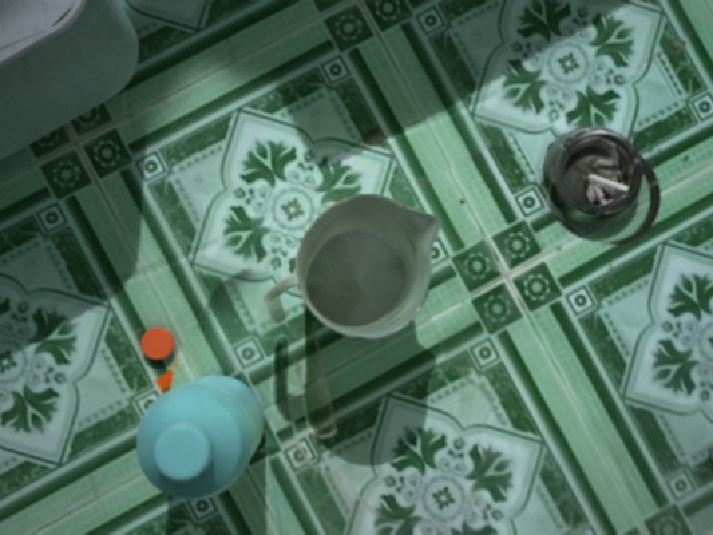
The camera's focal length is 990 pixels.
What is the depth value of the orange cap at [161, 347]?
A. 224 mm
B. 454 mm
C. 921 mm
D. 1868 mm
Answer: C
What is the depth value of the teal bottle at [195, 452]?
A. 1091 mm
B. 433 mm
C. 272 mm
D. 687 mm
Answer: D
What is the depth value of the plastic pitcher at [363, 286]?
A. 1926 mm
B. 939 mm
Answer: B
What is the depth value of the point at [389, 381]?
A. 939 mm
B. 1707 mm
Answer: A
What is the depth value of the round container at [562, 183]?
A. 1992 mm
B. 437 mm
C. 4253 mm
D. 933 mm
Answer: D
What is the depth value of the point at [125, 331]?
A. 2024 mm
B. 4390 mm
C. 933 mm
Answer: C
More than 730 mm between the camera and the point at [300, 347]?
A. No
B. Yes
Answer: B
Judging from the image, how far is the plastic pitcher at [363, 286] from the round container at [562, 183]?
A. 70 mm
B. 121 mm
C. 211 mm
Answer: C
